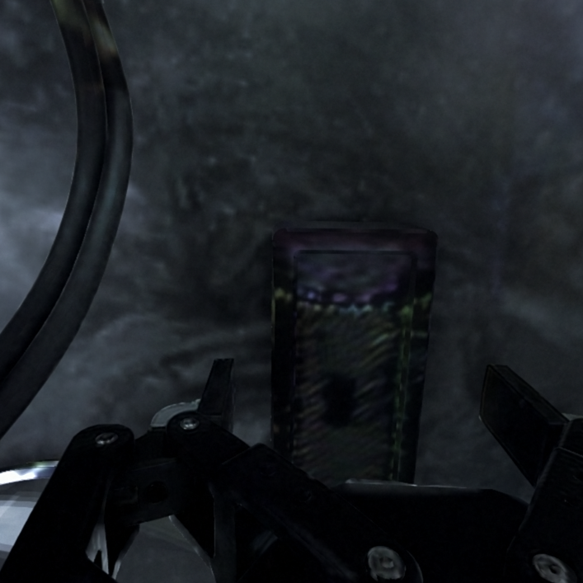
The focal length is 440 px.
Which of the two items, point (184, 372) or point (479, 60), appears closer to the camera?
point (479, 60)

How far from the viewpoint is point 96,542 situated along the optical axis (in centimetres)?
7.9

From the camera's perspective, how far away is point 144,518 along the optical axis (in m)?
0.104

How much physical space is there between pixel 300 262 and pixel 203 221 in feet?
0.146

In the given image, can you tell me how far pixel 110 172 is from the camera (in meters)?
0.084

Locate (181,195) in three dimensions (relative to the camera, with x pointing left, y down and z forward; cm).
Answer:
(4.0, -3.5, 16.0)

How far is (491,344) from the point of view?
0.591ft

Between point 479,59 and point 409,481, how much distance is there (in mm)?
151

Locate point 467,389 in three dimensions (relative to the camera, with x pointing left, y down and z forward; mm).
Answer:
(-73, 41, 185)

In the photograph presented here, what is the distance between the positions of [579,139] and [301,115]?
0.101 meters

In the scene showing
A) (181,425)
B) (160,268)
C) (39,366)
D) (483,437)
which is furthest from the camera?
(483,437)

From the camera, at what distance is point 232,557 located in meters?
0.091

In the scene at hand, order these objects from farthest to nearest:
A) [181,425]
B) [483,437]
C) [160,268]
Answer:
[483,437] → [160,268] → [181,425]

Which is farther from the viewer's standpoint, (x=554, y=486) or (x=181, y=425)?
(x=181, y=425)

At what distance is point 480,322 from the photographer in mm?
177

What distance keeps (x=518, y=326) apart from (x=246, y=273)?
0.110 metres

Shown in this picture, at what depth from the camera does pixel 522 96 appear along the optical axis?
15.6 cm

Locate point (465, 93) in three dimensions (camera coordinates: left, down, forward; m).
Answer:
(-0.061, -0.069, 0.155)

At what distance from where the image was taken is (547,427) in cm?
11.9

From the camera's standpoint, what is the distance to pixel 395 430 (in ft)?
0.519

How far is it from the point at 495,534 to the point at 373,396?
2.92 inches

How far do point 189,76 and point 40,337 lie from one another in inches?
4.43

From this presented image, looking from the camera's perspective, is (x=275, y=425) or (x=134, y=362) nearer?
(x=275, y=425)
